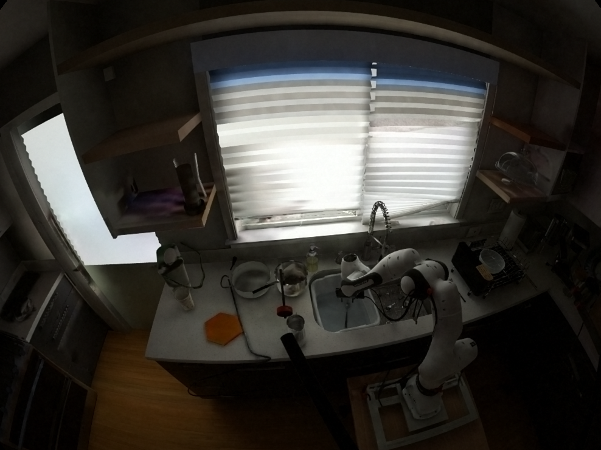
Of the surface at x=123, y=111 and the surface at x=345, y=365, the lower depth value goes to the surface at x=123, y=111.
distance from the surface at x=561, y=295 to the orange trivet at x=224, y=325 is roughly 213.6 centimeters
The surface at x=181, y=66 and the surface at x=276, y=339 are 126.3 centimeters apart.
The z-distance from the camera to the orange trivet at x=224, y=325 is 113.8 centimeters.
Weighing the surface at x=276, y=339 against the surface at x=181, y=66 for camera distance, the nearer is the surface at x=181, y=66.
